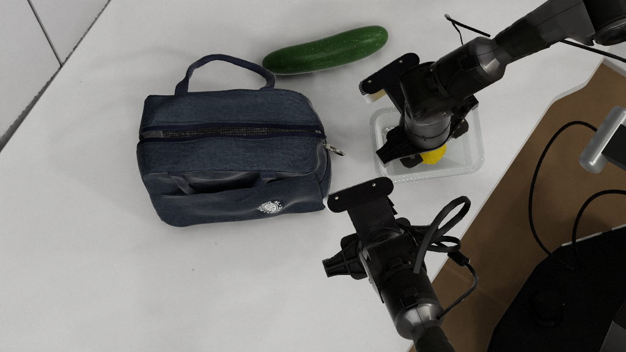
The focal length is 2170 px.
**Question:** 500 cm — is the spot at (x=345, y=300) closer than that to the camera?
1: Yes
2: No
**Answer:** 1: Yes

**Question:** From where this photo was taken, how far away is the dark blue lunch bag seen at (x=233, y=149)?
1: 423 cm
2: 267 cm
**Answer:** 2: 267 cm

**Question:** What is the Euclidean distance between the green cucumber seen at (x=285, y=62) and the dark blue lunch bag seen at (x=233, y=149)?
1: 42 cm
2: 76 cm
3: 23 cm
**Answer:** 3: 23 cm

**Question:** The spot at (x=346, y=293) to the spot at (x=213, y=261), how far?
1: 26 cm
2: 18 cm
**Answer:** 2: 18 cm

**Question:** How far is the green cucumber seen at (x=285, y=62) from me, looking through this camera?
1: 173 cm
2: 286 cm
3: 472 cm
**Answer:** 2: 286 cm

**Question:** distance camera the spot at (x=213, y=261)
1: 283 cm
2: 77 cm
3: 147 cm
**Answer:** 1: 283 cm

